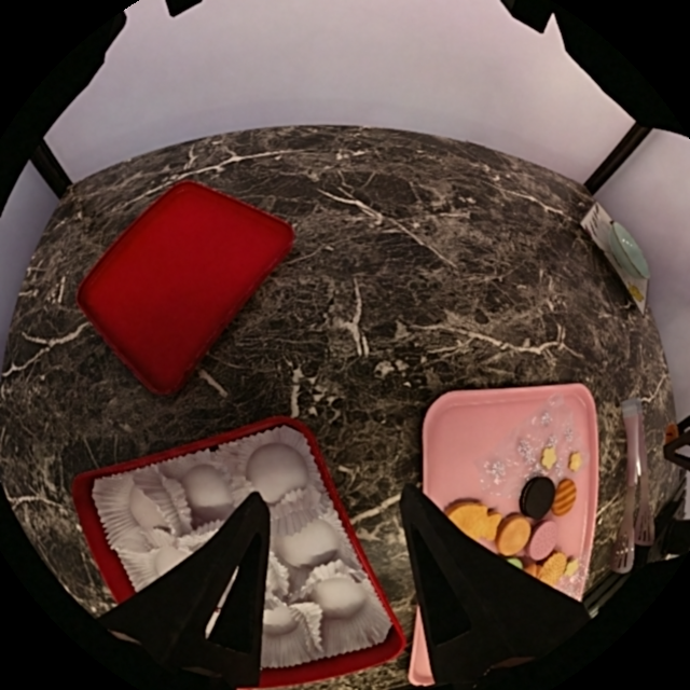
The red box lid at pixel (179,291) is how far from the black round cookie at pixel (536,506), in centimeters?
Roughly 37.3 centimeters in a straight line.
The clear wrapper at pixel (502,474) is how far from pixel (271,624), in centimeters?
Roughly 22.9 centimeters in a straight line.
Pixel (116,494) is how far from pixel (612,366), in centimeters?
Roughly 55.7 centimeters in a straight line.
